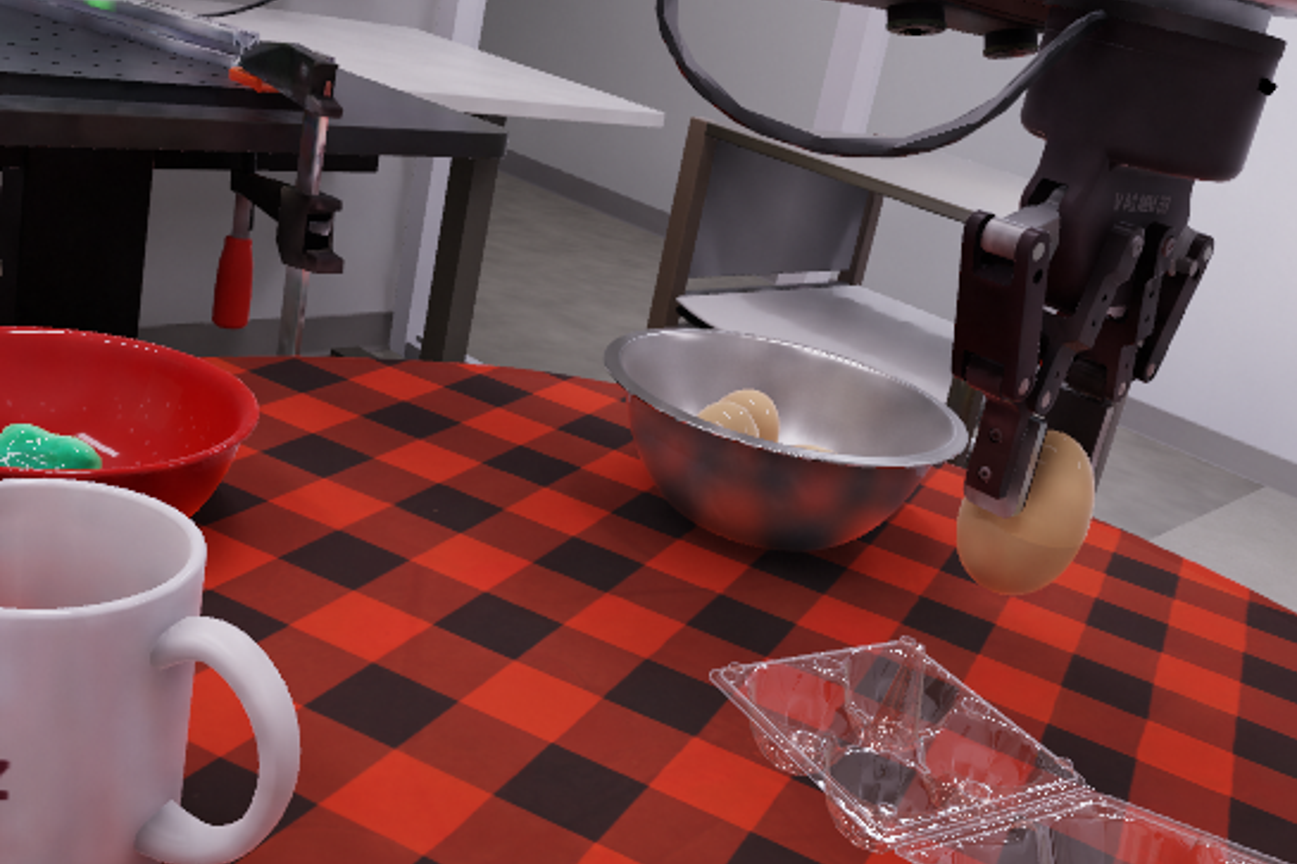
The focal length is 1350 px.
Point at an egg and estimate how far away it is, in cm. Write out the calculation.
Position in the image: (1053, 496)
Endpoints: (968, 571), (1091, 473)
Size in the image = √((1091 − 968)² + (571 − 473)²) = 157 px
Physical size ≈ 5.6 cm
Depth = focal length × physical size ÷ size in the image = 1350 × 5.6 ÷ 157 = 48.2 cm
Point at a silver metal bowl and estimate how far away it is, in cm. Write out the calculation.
Position in the image: (862, 493)
Endpoints: (628, 411), (923, 477)
Size in the image = √((923 − 628)² + (477 − 411)²) = 302 px
Physical size ≈ 15.4 cm
Depth = focal length × physical size ÷ size in the image = 1350 × 15.4 ÷ 302 = 68.8 cm
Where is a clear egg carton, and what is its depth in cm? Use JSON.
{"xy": [1000, 789], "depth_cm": 48.5}
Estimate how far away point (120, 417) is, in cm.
63.0
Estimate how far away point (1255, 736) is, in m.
0.632
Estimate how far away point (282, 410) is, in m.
0.741
